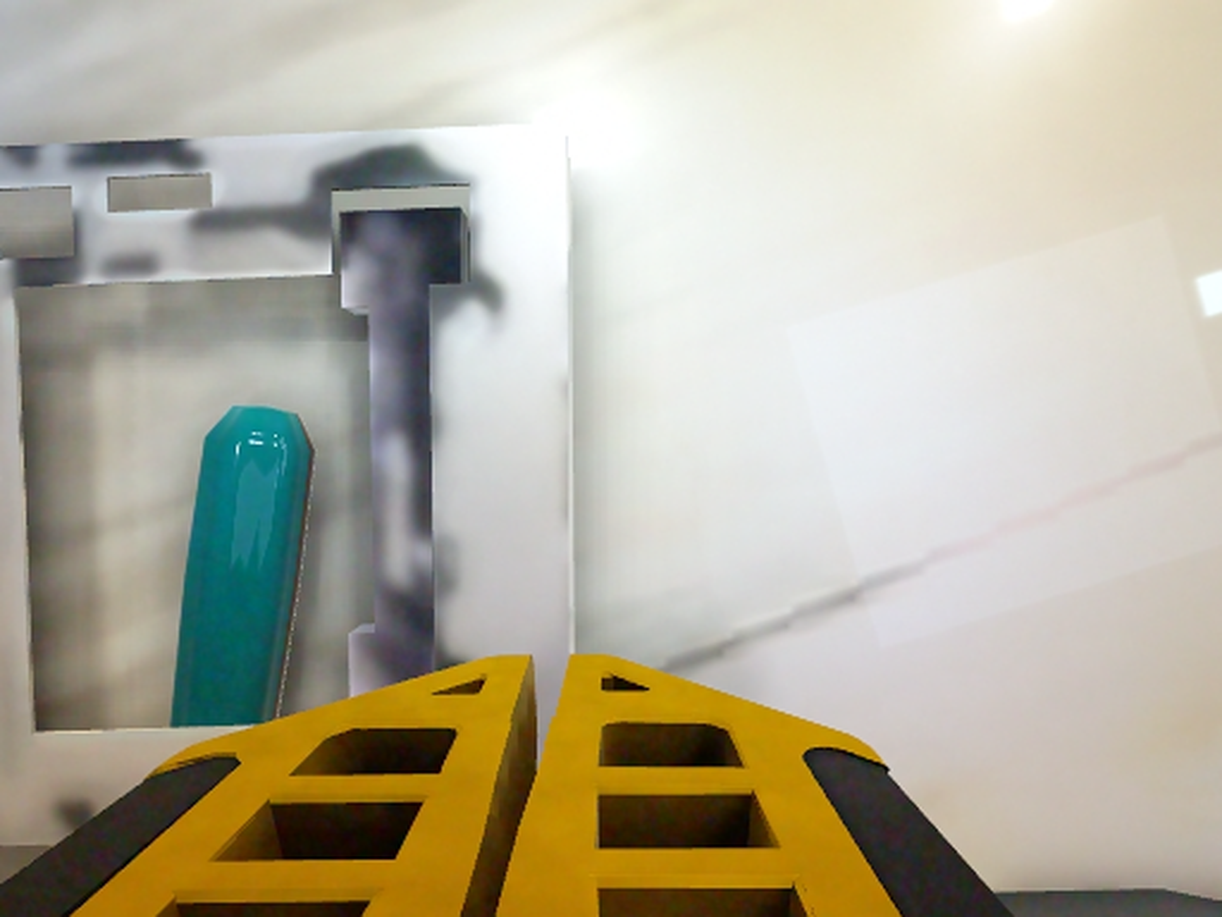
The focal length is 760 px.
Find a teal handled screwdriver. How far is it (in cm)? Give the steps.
Pixel: (249, 629)
Edge pixels: (223, 725), (263, 406)
Apparent size = √((263 - 223)² + (725 - 406)²) = 321 px
Real size ≈ 6.3 cm
Distance = focal length · real size / apparent size = 760 · 6.3 / 321 = 14.9 cm
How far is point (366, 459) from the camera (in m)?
0.169
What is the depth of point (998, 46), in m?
0.169
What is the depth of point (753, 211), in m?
0.169
